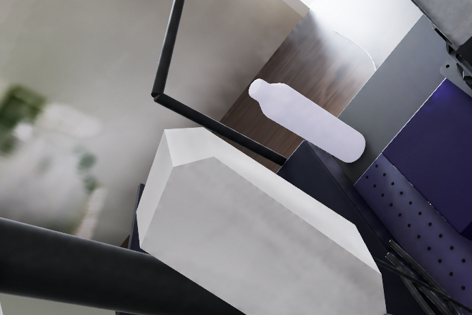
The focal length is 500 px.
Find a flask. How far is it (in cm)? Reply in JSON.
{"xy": [309, 119], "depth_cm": 80.7}
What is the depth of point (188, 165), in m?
0.152
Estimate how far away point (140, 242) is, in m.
0.161
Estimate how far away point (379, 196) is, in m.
0.820
